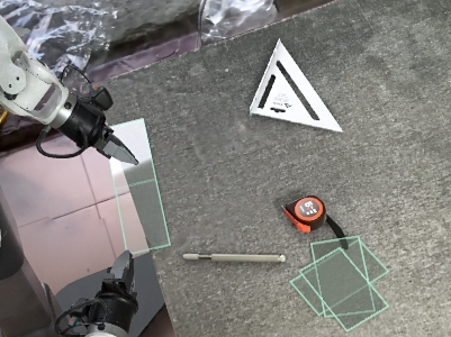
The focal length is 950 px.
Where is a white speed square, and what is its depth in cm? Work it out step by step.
Location: (282, 92)
Opposite edges: (265, 116), (310, 85)
Size in the image = sqrt((310 - 265)**2 + (116 - 85)**2) = 55 px
Actual size ~ 11.5 cm
Distance from the camera = focal length * actual size / size in the image = 950 * 11.5 / 55 = 198.6 cm
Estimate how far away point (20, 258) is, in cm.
170.2
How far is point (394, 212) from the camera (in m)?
1.751
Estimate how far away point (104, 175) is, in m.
2.899
